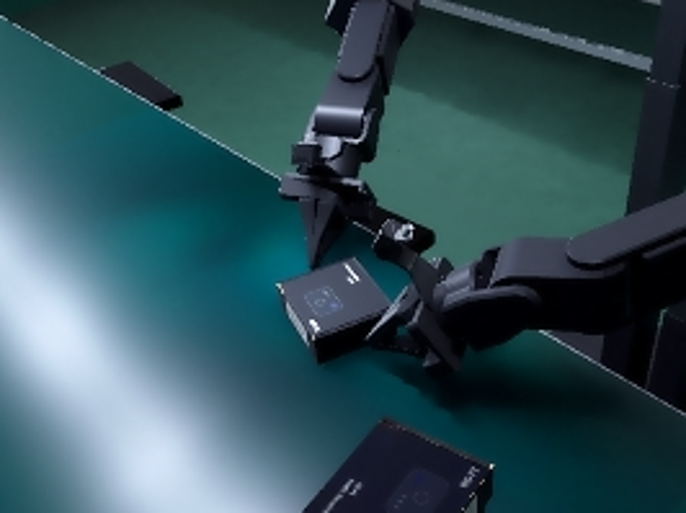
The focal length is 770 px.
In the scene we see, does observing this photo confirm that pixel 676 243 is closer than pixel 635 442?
Yes

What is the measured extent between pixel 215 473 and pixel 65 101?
918mm

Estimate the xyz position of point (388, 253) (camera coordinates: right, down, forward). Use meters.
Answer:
(0.040, -0.002, 0.673)

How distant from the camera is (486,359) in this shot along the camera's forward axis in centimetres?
76.1

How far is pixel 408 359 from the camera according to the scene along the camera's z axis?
77.3cm

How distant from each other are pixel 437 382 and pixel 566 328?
15.7 centimetres

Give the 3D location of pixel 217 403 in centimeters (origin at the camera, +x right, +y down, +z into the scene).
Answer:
(-12.3, 14.5, 75.2)

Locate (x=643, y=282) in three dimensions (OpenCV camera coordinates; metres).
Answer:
(0.243, 0.021, 0.613)

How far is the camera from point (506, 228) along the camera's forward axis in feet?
7.86

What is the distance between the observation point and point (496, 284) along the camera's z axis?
63.1cm

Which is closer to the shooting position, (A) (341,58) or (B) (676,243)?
(B) (676,243)

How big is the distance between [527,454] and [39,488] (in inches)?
17.30

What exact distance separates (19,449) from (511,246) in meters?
0.50

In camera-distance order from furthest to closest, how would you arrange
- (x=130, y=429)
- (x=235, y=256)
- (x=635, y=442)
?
(x=235, y=256) > (x=130, y=429) > (x=635, y=442)

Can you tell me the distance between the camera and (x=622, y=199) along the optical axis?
2454 millimetres

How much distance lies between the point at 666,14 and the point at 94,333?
77.9 cm

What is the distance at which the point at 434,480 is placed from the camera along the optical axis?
1.707 feet

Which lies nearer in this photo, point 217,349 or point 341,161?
point 217,349

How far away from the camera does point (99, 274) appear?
3.121 feet

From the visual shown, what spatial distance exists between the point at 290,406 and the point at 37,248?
0.47 meters

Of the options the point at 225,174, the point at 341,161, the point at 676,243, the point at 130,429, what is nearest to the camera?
the point at 676,243

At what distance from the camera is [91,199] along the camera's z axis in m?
1.10

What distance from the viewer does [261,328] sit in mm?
837
